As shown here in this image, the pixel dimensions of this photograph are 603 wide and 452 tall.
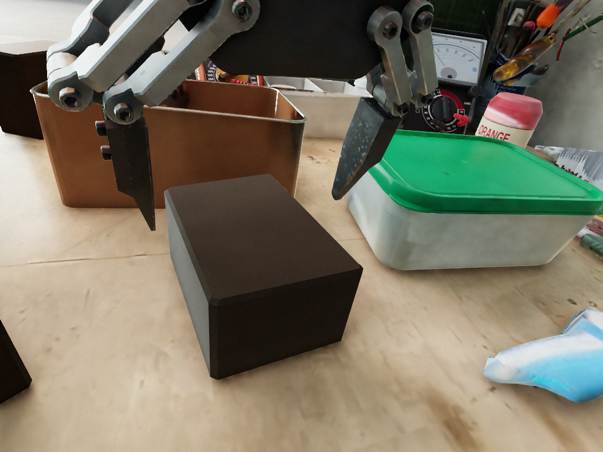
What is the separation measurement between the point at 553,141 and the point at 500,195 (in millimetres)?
495

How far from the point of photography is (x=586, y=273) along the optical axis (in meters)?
0.286

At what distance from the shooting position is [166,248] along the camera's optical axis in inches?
9.43

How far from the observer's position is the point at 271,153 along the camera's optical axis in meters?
0.272

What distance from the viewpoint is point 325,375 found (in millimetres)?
173

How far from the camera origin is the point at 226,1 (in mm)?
85

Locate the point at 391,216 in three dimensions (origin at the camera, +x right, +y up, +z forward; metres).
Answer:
(0.061, 0.006, 0.228)

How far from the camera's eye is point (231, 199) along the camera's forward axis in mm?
199

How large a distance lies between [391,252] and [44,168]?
1.046ft

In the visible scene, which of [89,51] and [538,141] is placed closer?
[89,51]

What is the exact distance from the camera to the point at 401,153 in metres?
0.272

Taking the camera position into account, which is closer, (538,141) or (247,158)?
(247,158)

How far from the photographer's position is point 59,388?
0.492 ft

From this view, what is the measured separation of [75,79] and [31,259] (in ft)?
0.580

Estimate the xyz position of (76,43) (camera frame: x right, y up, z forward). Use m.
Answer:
(-0.066, 0.053, 0.097)

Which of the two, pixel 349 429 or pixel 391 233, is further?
pixel 391 233

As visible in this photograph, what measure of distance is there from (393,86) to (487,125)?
355 mm

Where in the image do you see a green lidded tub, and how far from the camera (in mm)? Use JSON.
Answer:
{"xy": [431, 235], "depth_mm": 226}
